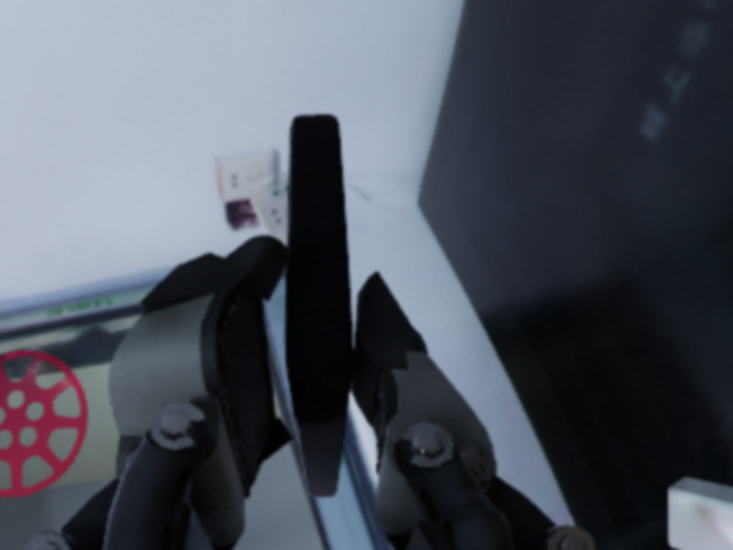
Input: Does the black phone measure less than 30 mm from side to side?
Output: Yes
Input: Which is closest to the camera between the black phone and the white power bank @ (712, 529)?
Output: The black phone
